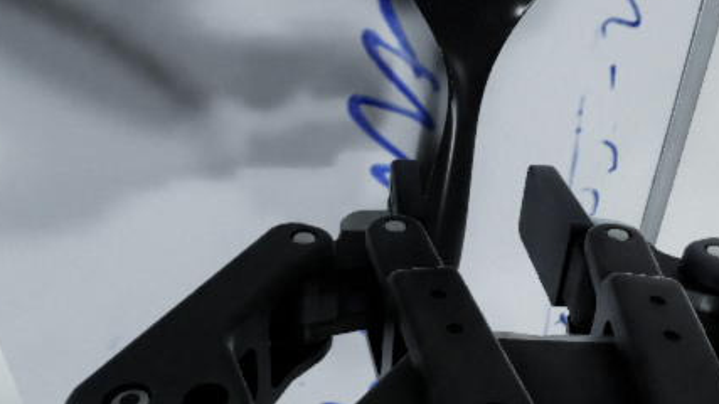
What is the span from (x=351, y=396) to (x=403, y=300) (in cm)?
17.3

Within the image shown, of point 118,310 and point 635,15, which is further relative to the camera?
point 635,15

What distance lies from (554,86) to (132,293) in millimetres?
161

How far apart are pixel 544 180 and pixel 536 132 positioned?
8.1 centimetres

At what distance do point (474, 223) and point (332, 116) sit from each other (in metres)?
0.080

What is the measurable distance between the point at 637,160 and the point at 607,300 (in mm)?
180

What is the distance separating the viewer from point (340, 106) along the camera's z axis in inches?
7.40

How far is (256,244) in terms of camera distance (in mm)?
115

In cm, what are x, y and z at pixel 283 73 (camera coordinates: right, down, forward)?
(-2.2, -3.7, 17.5)

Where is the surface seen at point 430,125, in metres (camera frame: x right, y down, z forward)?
(0.024, -0.026, 0.206)

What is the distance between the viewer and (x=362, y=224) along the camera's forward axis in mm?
136

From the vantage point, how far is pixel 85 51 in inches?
5.95

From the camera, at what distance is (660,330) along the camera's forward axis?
0.088 metres

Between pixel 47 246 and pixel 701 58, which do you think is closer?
pixel 47 246

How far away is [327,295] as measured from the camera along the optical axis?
0.119 meters

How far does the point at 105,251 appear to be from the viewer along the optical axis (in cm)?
17.8

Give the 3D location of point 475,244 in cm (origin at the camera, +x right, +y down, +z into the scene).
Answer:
(4.7, 1.7, 24.3)

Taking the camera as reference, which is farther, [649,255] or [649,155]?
[649,155]

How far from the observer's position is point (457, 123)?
185 mm

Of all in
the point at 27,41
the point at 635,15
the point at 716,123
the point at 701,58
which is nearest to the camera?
the point at 27,41

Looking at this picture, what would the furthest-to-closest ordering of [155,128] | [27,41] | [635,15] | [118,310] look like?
[635,15] → [118,310] → [155,128] → [27,41]

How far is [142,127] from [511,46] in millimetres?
120

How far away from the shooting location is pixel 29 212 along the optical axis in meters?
0.164
